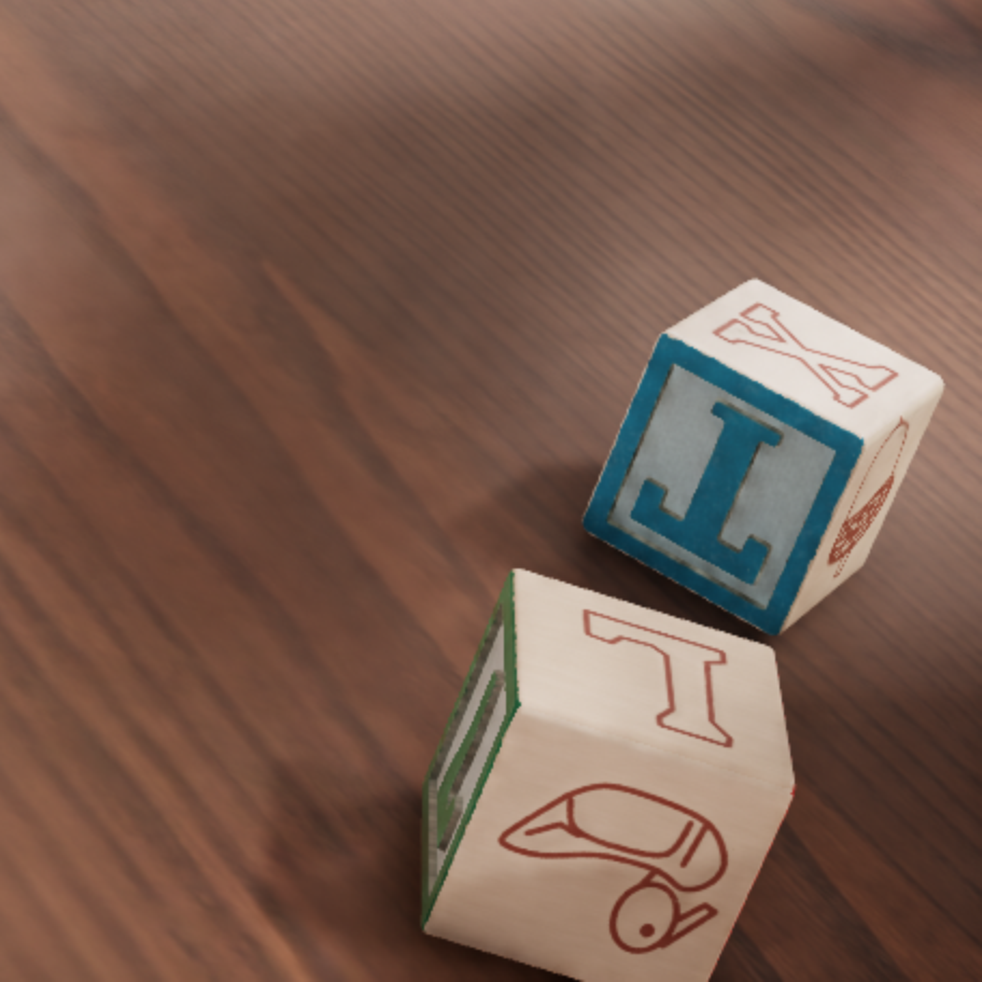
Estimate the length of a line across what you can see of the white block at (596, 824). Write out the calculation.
True size ~ 4.0 cm
Opposite edges: (551, 970), (662, 614)
Size in the image = sqrt((662 - 551)**2 + (970 - 614)**2) = 373 px
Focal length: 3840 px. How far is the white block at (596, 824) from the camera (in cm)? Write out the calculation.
Distance from the camera = focal length * true size / size in the image = 3840 * 4.0 / 373 = 41.2 cm
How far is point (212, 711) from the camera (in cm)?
42.1
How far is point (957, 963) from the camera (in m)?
0.423
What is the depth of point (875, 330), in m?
0.578
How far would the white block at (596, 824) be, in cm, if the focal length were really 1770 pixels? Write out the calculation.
Distance from the camera = focal length * true size / size in the image = 1770 * 4.0 / 373 = 19.0 cm
